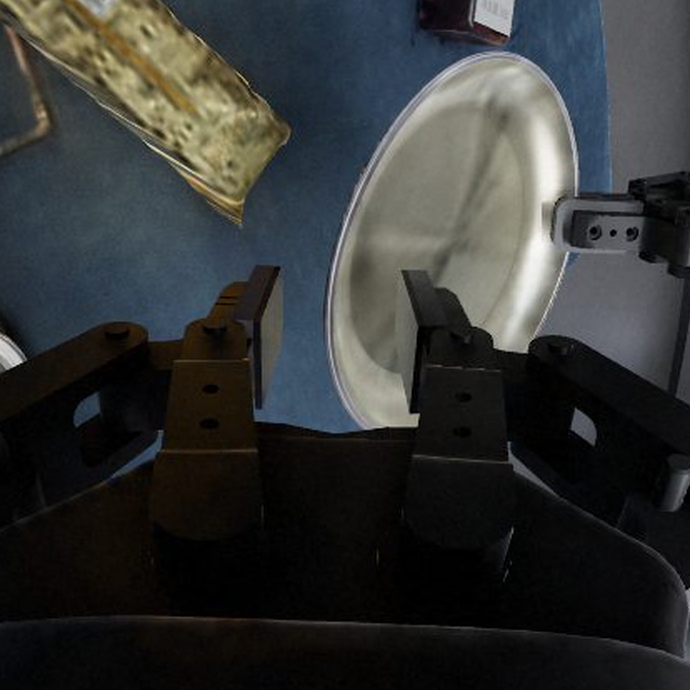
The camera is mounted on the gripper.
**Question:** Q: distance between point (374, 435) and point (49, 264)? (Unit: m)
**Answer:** 0.230

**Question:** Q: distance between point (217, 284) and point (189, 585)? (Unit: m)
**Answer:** 0.284

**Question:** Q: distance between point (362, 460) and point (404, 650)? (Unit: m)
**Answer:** 0.055

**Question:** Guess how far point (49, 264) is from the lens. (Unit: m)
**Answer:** 0.261

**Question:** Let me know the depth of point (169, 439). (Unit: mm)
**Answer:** 75

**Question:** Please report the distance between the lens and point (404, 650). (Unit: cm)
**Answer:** 2.8

